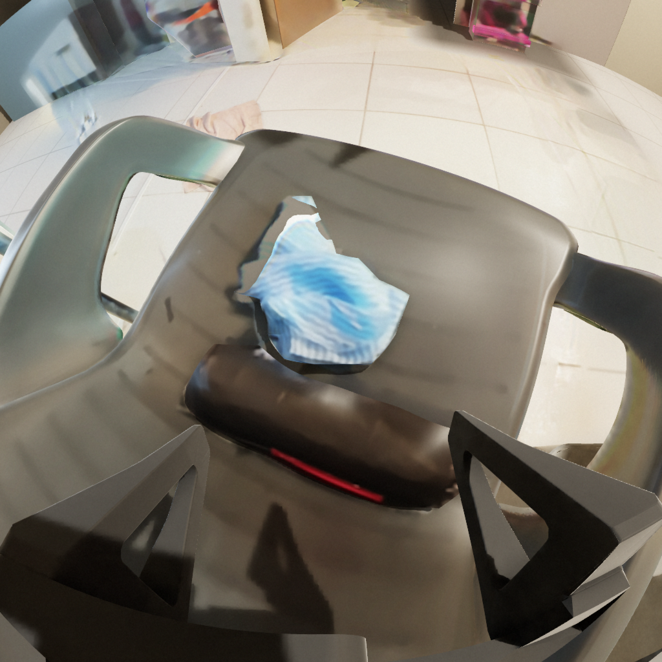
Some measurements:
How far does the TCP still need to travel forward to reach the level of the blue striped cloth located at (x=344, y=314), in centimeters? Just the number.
15.8
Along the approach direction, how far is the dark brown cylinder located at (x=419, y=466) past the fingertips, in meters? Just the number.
0.071
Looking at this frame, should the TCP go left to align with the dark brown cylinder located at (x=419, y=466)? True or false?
False
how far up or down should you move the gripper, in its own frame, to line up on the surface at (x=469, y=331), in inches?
down 1.7
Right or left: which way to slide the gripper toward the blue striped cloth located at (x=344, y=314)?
right
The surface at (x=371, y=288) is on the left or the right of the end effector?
right
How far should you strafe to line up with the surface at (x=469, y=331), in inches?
right 5.1
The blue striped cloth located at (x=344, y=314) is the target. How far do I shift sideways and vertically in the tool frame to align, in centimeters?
right 1.7, down 2.4
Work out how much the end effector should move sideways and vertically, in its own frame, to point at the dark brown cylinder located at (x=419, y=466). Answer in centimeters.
right 6.8, down 10.6
